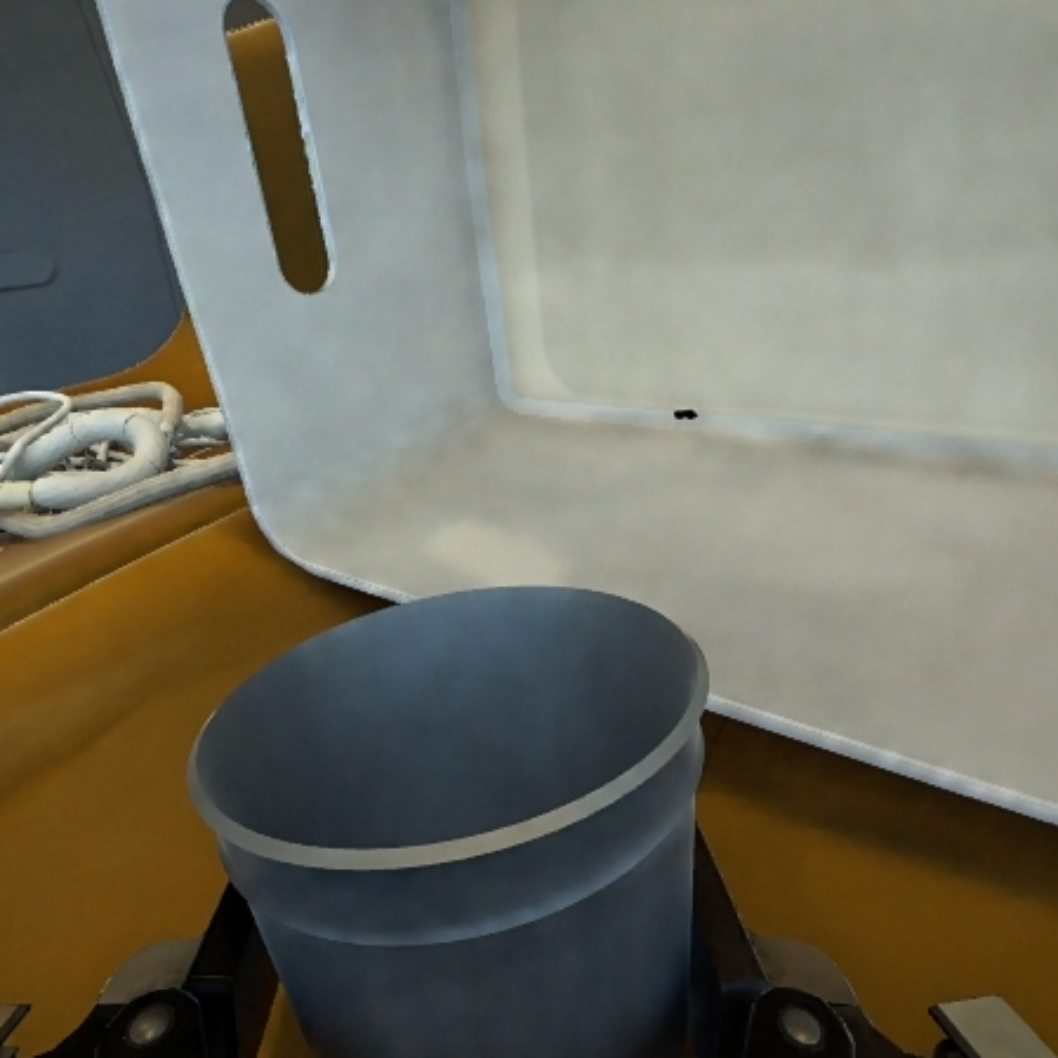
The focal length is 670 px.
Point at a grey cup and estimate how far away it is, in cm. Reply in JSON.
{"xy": [507, 1012], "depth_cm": 7.6}
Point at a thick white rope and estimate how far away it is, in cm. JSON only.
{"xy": [53, 446], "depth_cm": 42.2}
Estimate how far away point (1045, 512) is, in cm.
21.9
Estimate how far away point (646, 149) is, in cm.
27.4
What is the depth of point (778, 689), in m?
0.170
